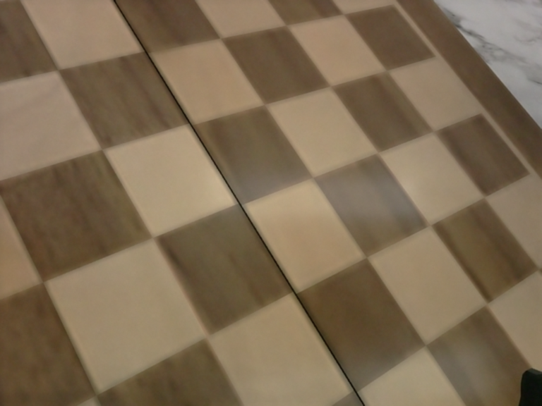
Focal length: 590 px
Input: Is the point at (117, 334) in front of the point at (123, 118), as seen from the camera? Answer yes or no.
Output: yes
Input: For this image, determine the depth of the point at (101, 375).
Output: around 0.138 meters
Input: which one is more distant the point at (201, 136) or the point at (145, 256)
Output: the point at (201, 136)
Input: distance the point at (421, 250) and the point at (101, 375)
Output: around 0.105 meters
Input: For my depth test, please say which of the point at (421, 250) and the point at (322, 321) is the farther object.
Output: the point at (421, 250)
